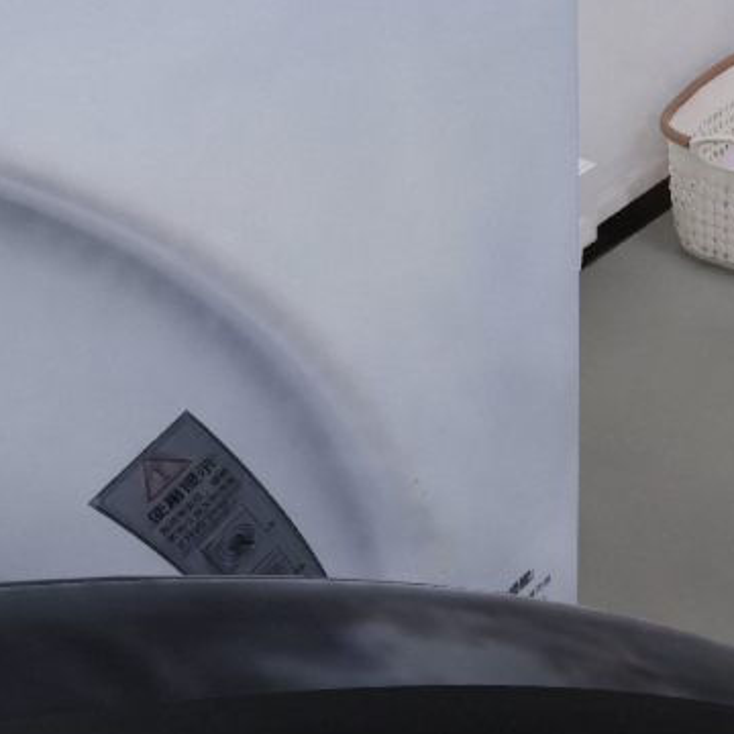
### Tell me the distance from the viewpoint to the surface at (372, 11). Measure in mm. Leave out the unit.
241

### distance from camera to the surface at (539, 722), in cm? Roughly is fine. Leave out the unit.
10

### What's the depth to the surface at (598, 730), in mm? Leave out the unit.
101

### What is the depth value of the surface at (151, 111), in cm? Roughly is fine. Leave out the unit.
21

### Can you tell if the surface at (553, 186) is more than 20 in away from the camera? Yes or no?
No.

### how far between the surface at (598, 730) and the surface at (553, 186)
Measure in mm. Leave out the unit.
222

